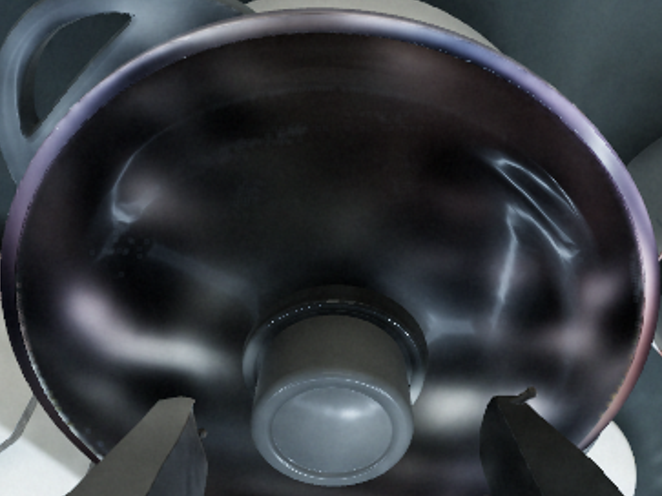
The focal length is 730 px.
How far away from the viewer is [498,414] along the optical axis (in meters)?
0.114

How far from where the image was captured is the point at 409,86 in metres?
0.107

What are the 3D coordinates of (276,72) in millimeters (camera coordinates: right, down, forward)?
(-8, -26, 107)

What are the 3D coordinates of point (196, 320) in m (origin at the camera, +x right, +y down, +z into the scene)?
(-0.023, 0.012, 0.126)

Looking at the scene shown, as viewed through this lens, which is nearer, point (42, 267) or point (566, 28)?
point (42, 267)

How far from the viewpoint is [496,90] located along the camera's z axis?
0.361ft

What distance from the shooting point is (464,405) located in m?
0.136

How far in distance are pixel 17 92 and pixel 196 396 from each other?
62mm

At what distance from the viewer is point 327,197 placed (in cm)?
11.5

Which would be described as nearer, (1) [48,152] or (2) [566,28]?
(1) [48,152]

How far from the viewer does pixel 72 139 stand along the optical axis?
4.62 inches

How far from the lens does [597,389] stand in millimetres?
137

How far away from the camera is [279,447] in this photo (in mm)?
120

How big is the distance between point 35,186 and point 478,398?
86 mm

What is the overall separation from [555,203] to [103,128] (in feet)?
0.235

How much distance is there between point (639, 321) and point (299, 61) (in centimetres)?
7.7

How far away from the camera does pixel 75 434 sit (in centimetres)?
15.0

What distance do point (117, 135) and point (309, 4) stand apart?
4.4 cm

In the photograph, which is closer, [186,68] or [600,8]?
[186,68]

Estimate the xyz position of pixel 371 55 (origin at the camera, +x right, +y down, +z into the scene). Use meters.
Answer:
(0.006, -0.028, 0.107)
